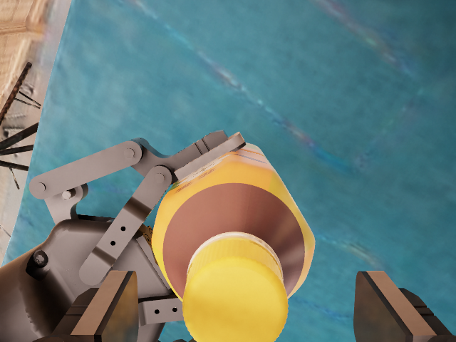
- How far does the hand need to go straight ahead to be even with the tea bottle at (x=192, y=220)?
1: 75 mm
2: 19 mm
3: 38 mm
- 3
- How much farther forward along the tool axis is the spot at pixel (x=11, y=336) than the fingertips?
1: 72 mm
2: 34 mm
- 1
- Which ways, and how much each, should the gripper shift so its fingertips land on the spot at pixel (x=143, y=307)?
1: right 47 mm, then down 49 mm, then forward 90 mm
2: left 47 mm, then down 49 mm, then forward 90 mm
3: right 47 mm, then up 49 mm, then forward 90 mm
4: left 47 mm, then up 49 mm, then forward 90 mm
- 2
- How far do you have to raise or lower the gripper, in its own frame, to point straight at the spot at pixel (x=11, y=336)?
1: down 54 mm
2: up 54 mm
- 1
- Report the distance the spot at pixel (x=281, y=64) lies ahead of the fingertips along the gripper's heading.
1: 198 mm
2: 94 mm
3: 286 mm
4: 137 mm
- 3
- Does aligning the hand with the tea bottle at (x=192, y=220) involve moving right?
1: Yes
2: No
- 2
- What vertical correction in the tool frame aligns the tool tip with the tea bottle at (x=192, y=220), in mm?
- up 13 mm
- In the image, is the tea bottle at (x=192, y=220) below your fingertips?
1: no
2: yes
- 1
